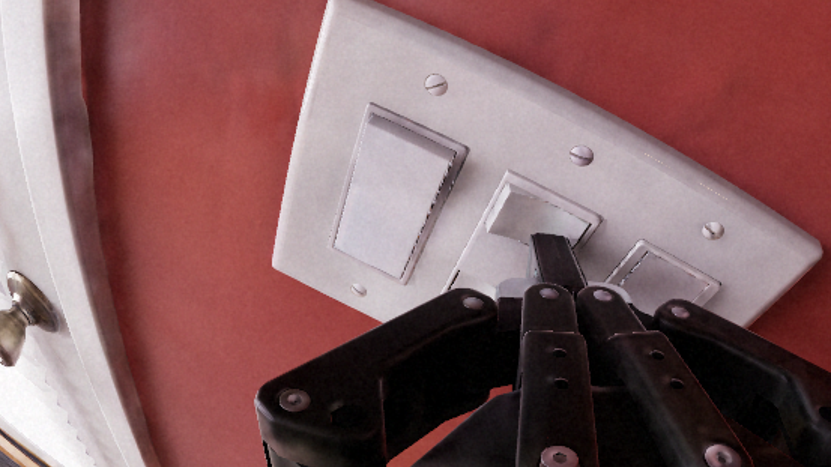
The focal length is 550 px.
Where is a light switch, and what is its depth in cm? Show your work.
Position in the image: (379, 224)
Opposite edges: (351, 181), (428, 214)
Apparent size = √((428 - 351)² + (214 - 181)²) = 84 px
True size ≈ 2.7 cm
Distance from the camera = focal length · true size / apparent size = 550 · 2.7 / 84 = 17.7 cm
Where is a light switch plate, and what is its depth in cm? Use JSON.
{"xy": [510, 108], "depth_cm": 14.8}
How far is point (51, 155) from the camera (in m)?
0.205
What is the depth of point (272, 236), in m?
0.221
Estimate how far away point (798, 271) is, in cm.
15.3
